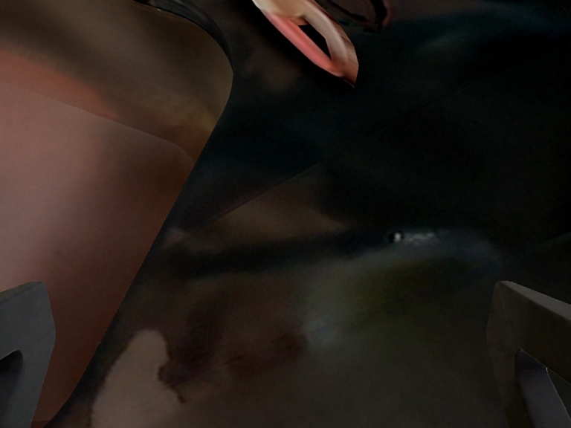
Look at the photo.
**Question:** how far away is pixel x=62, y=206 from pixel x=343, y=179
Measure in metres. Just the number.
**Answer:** 0.248

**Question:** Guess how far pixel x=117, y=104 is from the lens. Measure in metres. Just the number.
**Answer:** 0.488

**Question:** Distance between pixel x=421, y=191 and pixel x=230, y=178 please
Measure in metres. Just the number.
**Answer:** 0.100

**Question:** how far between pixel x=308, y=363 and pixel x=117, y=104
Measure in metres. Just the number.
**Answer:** 0.303

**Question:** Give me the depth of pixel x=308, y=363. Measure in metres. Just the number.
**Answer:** 0.277

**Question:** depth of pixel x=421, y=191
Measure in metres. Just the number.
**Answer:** 0.314

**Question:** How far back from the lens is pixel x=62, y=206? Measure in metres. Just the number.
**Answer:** 0.460

